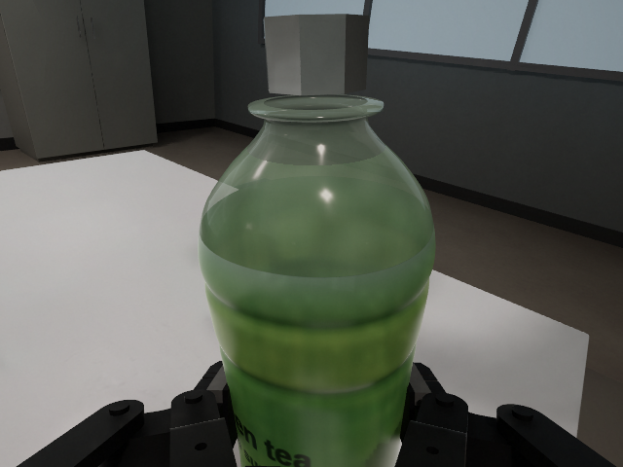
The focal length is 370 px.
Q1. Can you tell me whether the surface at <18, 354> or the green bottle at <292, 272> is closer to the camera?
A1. The green bottle at <292, 272>.

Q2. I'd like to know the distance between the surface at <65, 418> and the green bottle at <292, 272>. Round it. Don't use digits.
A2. Twenty-five centimetres.

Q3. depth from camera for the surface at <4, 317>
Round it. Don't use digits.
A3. Thirty-two centimetres.

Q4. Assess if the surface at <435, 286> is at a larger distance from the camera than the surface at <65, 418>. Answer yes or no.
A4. Yes.

